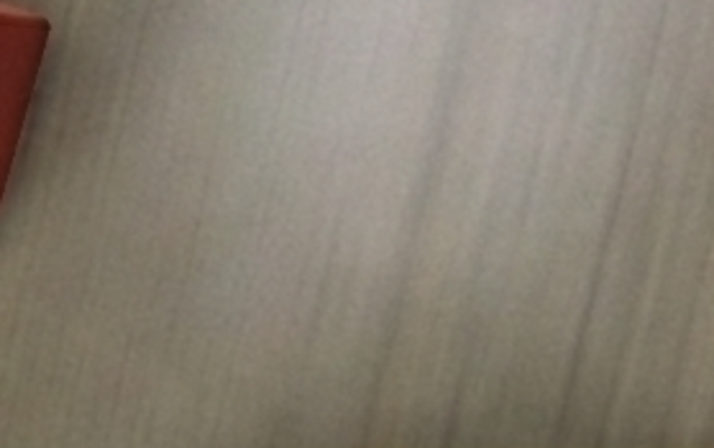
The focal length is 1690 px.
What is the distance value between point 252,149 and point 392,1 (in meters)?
0.030

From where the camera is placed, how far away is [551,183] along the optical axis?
0.244 metres

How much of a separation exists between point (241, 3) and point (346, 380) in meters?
0.057

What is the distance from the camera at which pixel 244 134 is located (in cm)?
24.8

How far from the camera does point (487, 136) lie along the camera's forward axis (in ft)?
0.802

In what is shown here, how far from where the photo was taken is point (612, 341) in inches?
9.66

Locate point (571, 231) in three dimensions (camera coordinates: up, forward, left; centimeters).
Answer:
(-0.1, 24.5, -3.1)

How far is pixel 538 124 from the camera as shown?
24.4cm

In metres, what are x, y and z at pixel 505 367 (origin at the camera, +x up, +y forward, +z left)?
(-0.021, 0.247, -0.022)

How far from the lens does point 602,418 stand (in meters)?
0.247

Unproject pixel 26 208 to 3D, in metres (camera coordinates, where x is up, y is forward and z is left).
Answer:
(0.002, 0.251, 0.048)

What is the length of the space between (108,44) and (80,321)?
0.041 metres

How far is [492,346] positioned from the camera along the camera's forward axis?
24.7 centimetres

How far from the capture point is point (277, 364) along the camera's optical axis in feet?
0.821

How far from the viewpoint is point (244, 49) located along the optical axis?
24.7 cm

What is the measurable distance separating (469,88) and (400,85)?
10mm

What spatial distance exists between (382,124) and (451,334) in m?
0.032

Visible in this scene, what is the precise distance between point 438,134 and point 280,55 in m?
0.026
